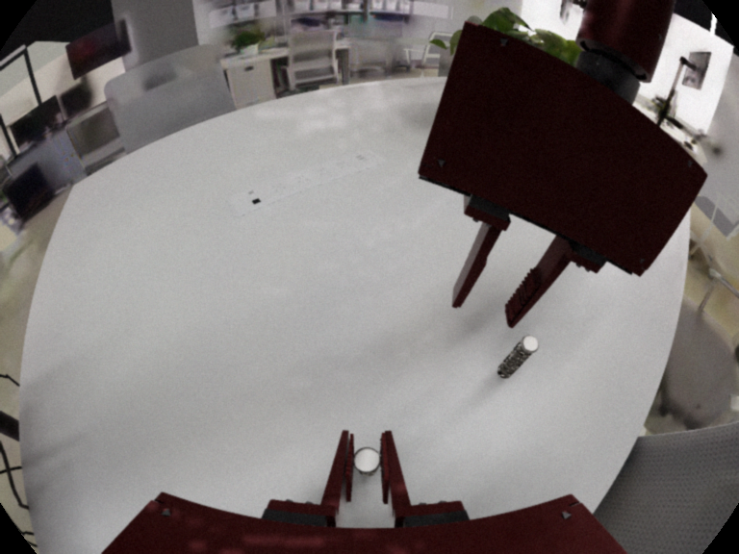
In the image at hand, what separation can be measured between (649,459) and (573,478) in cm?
10.1

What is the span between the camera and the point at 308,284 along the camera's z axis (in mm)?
337

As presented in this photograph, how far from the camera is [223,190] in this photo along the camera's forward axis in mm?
477

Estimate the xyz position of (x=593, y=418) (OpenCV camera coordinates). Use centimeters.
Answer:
(22.9, 14.5, 22.0)

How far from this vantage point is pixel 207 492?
0.182m

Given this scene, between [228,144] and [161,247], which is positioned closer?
[161,247]

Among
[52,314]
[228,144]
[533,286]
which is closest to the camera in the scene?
[533,286]

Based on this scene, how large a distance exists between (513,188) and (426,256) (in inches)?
9.20

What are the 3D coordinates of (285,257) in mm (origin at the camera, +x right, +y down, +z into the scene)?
(-106, -25, 365)

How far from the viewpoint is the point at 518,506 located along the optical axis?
177 mm

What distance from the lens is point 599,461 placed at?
7.48 inches

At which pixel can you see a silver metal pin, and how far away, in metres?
(369, 457), 0.154 metres

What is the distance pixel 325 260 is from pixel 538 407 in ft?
0.950

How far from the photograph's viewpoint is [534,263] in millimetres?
363

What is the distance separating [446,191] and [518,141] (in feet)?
1.187

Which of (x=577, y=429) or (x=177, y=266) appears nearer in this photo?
(x=577, y=429)

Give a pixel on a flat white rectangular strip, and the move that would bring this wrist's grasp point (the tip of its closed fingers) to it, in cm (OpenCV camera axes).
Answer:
(245,201), offset (-19.9, -22.6, 28.2)

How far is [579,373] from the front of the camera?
0.256 m

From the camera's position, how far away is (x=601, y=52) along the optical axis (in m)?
0.084
